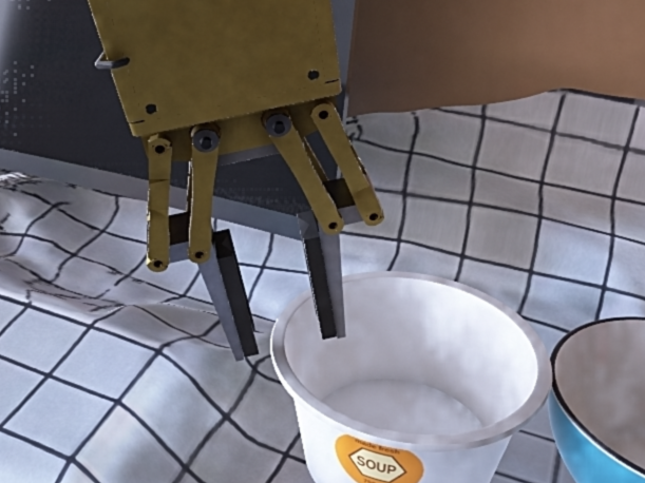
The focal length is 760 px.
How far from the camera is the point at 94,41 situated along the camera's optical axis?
0.496m

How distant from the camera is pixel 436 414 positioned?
467 millimetres

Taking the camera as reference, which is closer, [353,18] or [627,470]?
[627,470]

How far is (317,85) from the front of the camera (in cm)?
28.5

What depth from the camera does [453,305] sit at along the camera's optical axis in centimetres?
46.4

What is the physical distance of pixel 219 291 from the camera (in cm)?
35.4

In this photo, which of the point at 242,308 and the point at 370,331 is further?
the point at 370,331

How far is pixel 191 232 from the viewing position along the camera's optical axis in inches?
12.74

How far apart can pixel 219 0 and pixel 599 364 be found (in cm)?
32.3

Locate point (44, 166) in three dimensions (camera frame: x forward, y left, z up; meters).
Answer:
(0.541, 0.202, 0.055)

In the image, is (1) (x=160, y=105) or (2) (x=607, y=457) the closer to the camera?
(1) (x=160, y=105)

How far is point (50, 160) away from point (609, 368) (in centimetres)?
39.6

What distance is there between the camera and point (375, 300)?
471 mm

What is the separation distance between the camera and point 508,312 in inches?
17.37

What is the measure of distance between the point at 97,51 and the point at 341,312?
25.8cm

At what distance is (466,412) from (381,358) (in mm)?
59

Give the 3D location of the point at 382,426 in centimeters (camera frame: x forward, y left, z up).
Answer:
(45.7, -3.5, -10.8)
